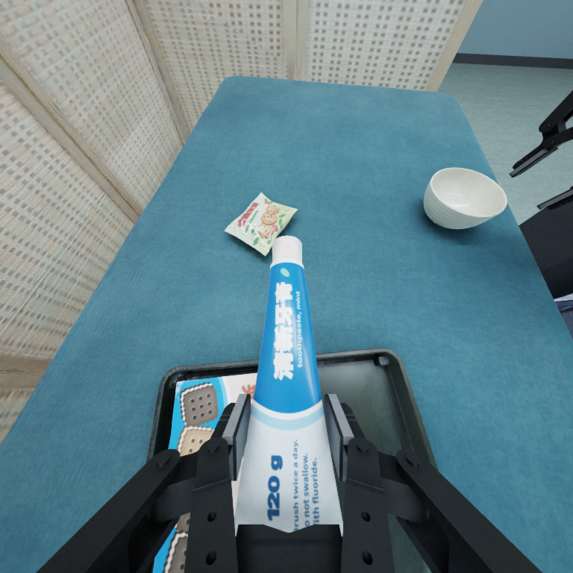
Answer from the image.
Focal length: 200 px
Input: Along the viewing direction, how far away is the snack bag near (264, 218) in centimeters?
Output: About 33.9 centimetres.
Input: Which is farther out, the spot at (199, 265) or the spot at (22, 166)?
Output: The spot at (22, 166).
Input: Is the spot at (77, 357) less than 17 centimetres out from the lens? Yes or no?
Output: No.
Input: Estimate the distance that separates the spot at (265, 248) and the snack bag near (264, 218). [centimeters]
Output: About 5.4 centimetres.
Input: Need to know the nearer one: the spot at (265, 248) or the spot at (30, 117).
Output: The spot at (265, 248).
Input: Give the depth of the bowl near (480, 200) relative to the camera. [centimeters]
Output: About 36.4 centimetres.
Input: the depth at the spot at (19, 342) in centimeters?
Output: About 43.1 centimetres.
